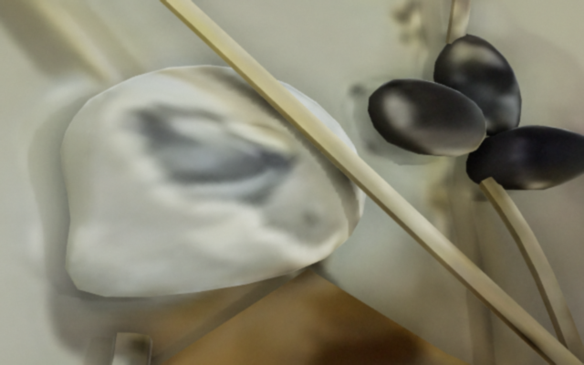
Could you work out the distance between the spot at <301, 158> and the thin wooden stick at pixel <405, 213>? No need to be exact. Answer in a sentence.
The vector from the spot at <301, 158> to the thin wooden stick at pixel <405, 213> has a length of 3cm.
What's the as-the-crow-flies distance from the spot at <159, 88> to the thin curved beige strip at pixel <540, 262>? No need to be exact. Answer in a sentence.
The thin curved beige strip at pixel <540, 262> lies at a distance from the spot at <159, 88> of about 11cm.
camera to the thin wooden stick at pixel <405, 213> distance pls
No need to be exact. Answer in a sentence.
The camera is separated from the thin wooden stick at pixel <405, 213> by 23cm.
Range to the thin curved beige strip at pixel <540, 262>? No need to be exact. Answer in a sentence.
The z-distance from the camera to the thin curved beige strip at pixel <540, 262> is 25cm.
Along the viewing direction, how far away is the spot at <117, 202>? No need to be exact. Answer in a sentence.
The photo places the spot at <117, 202> at a depth of 23cm.
